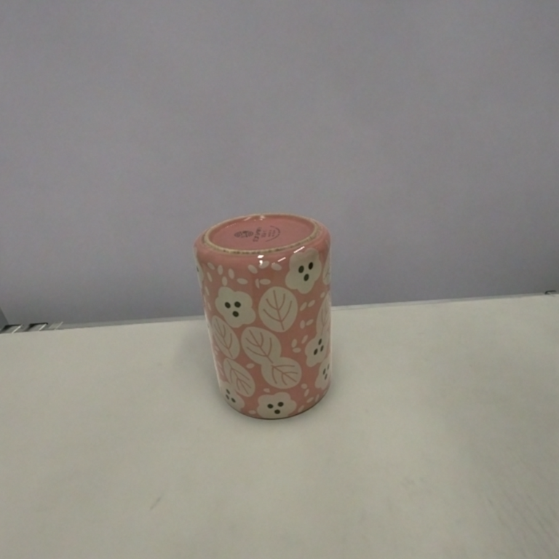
[request] What is the distance between the camera and the pink patterned mug located at 267,356?
a. 0.192 m b. 0.019 m c. 0.041 m d. 0.088 m
[reply] a.
[request] Depth of the spot at 413,522 from the viewer?
a. 0.041 m b. 0.310 m c. 0.158 m d. 0.081 m
[reply] c.
[request] Range to the spot at 458,365?
a. 0.491 m b. 0.252 m
[reply] b.
[request] the depth at the spot at 321,378?
a. 0.370 m b. 0.220 m
[reply] b.
[request] How much distance separates the camera from the spot at 89,391?
a. 0.181 m b. 0.254 m
[reply] b.
[request] Nearer to camera: the spot at 442,470, or the spot at 391,416?
a. the spot at 442,470 b. the spot at 391,416
[reply] a.
[request] Not the pixel distance, the real one: how far is the pink patterned mug located at 267,356 from the spot at 442,470?
a. 0.025 m b. 0.246 m c. 0.115 m d. 0.054 m
[reply] c.
